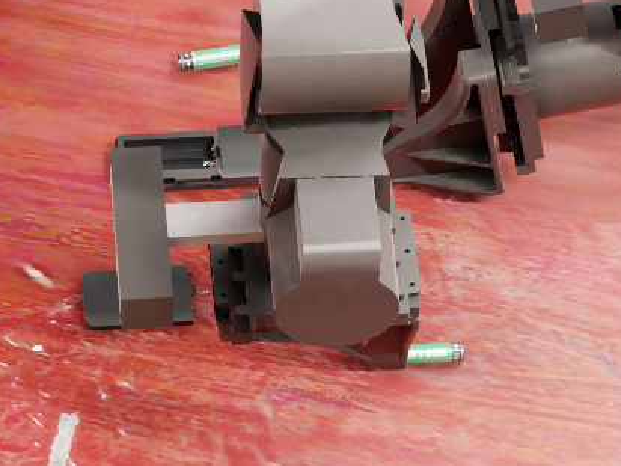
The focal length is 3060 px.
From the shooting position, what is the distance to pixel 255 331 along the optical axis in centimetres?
150.2

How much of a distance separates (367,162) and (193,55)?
0.33 meters

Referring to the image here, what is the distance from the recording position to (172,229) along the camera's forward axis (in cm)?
146.8

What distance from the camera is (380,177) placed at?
1377mm

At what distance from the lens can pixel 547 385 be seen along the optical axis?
1585 millimetres

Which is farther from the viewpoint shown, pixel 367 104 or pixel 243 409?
pixel 243 409

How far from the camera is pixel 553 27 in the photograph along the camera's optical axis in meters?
1.52

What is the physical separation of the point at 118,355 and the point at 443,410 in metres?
0.17

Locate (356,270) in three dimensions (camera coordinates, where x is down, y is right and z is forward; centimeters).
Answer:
(1.7, 2.0, 135.8)

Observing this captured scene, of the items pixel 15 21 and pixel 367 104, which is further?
pixel 15 21

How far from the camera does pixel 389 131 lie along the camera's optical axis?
1.66 m

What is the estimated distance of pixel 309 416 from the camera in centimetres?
156.6

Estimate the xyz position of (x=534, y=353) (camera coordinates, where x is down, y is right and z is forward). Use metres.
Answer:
(0.063, 0.116, 1.597)

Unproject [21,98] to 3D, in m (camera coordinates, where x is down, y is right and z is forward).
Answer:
(-0.074, -0.159, 1.679)

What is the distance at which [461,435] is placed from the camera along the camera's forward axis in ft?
5.13

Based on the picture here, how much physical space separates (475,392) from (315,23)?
29.8 cm

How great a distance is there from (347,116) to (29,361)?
0.889ft

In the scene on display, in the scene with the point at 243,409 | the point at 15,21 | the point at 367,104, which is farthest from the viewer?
the point at 15,21

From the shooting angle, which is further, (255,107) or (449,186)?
(449,186)

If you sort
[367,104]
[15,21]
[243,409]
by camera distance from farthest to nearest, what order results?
[15,21]
[243,409]
[367,104]

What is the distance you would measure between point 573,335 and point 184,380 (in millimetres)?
206

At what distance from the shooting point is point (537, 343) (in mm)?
1601

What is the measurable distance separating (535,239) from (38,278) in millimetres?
266
